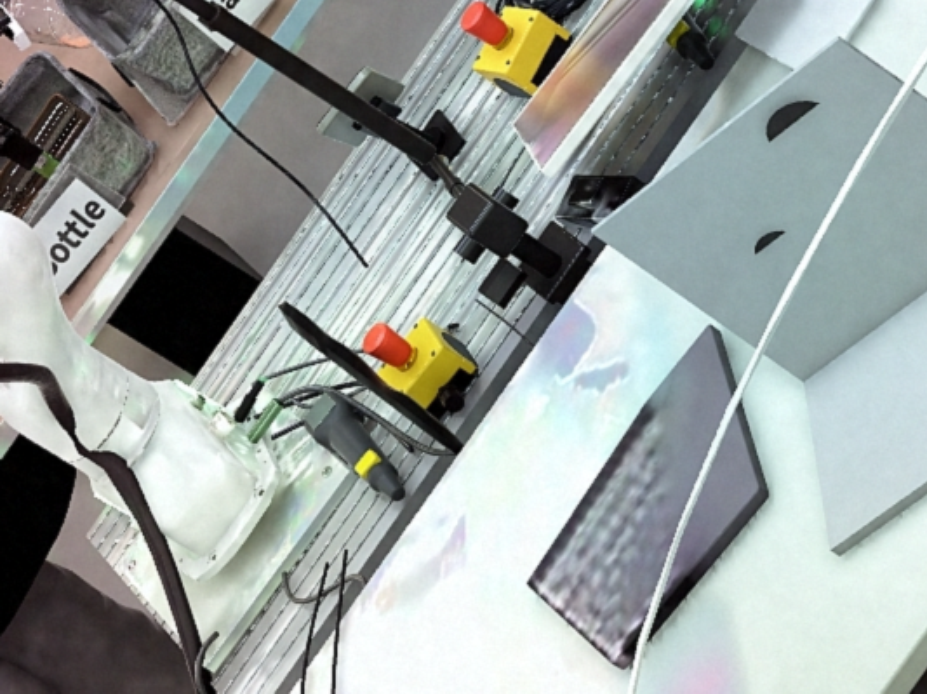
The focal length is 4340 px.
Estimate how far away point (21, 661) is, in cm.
541.8
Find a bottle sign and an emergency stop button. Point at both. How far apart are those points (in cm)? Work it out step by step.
Bottle sign: at (91, 218), depth ≈ 455.4 cm
Emergency stop button: at (526, 54), depth ≈ 433.5 cm
Offset in the image plane ≈ 48.4 cm
Depth offset = 455.4 - 433.5 = 21.9 cm
Distance = √(offset in the image plane² + depth offset²) = √(48.4² + 21.9²) = 53.1 cm
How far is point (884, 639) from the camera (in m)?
3.46
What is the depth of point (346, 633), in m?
4.04
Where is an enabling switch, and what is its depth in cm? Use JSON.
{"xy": [380, 475], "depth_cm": 418.5}
